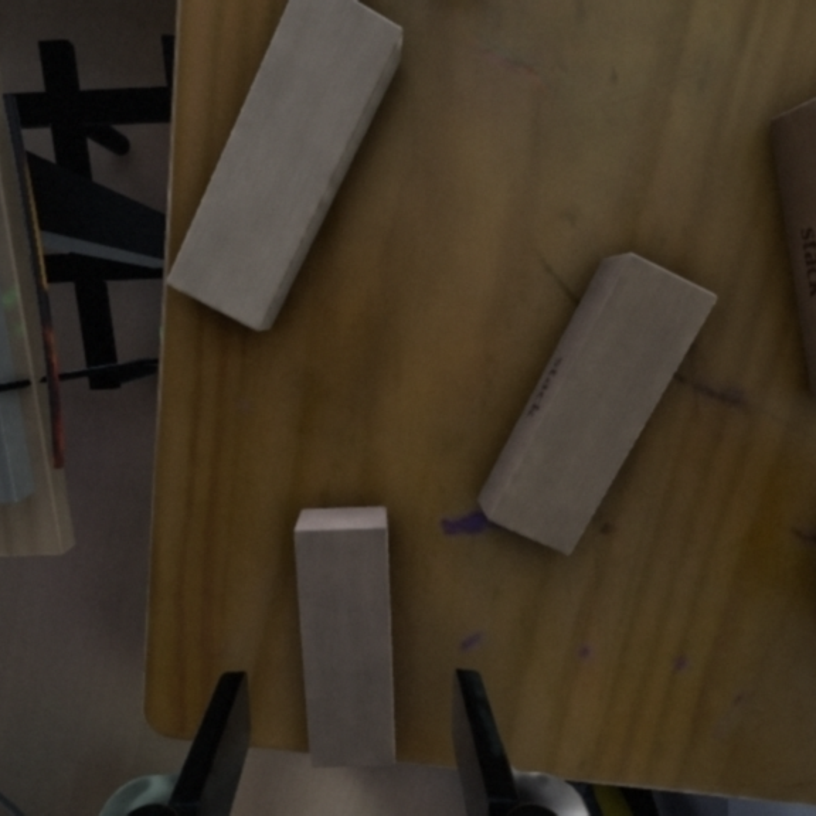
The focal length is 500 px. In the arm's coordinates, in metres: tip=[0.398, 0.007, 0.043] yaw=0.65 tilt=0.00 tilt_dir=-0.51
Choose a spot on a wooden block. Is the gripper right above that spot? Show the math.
Wooden block: at (337, 648)
Spot straight below the gripper: (354, 667)
Offset right in the picture ≈ -0.004 m
Offset up in the picture ≈ 0.006 m
Picture right, in the arm's axes = (cos(yaw), sin(yaw)) = (cos(0.65), sin(0.65)) = (0.796, 0.605)
Picture up, in the arm's axes = (-sin(yaw), cos(yaw)) = (-0.605, 0.796)
Move = offset right * picture right + offset up * picture up = -0.004 * (0.796, 0.605) + 0.006 * (-0.605, 0.796) = (-0.007, 0.002) m
Goal = tip + move = (0.398, 0.007) + (-0.007, 0.002) = (0.391, 0.009) m
Length of the move = sqrt((-0.007)^2 + 0.002^2) = 0.007 m
Lined up (within 0.02 m)? 0.007 < 0.02, so yes
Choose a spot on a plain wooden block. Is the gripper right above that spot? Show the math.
Plain wooden block: at (318, 68)
Spot straight below the gripper: (354, 667)
Offset right in the picture ≈ -0.007 m
Offset up in the picture ≈ 0.151 m
Picture right, in the arm's axes = (cos(yaw), sin(yaw)) = (cos(0.65), sin(0.65)) = (0.796, 0.605)
Picture up, in the arm's axes = (-sin(yaw), cos(yaw)) = (-0.605, 0.796)
Move = offset right * picture right + offset up * picture up = -0.007 * (0.796, 0.605) + 0.151 * (-0.605, 0.796) = (-0.097, 0.116) m
Goal = tip + move = (0.398, 0.007) + (-0.097, 0.116) = (0.301, 0.123) m
Length of the move = sqrt((-0.097)^2 + 0.116^2) = 0.151 m
Lined up (within 0.02 m)? 0.151 >= 0.02, so no
